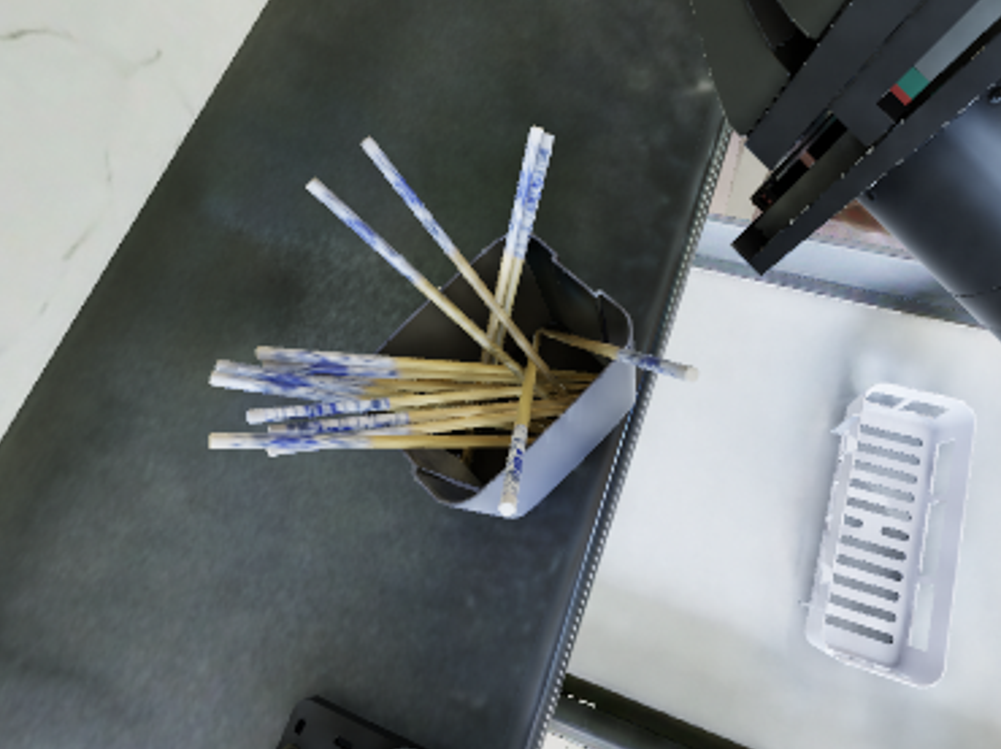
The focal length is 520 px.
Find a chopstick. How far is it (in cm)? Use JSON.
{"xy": [385, 420], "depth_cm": 29.5}
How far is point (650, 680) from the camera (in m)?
0.523
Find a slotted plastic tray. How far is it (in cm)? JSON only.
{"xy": [945, 425], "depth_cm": 52.5}
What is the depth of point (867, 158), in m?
0.106
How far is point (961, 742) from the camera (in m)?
0.473
